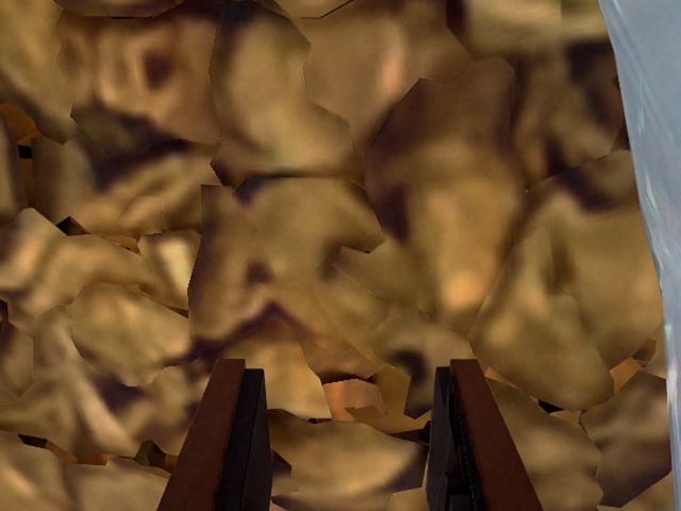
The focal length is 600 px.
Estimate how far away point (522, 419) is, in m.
0.102
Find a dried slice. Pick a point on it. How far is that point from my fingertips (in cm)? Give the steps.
Where the fingertips would meet: pixel (347, 425), depth: about 9.8 cm
Dried slice: pixel (343, 459), depth: about 10.4 cm
Ahead = object depth - fingertip depth = 10.4 - 9.8 = 0.6 cm
Right of the fingertips: about -0.1 cm
Down from the fingertips: about 0.7 cm
Total distance = sqrt(ahead^2 + right^2 + down^2) = sqrt(0.6^2 + (-0.1)^2 + 0.7^2) = 0.9 cm
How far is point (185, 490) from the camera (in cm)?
7.1
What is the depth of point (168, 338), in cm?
13.1
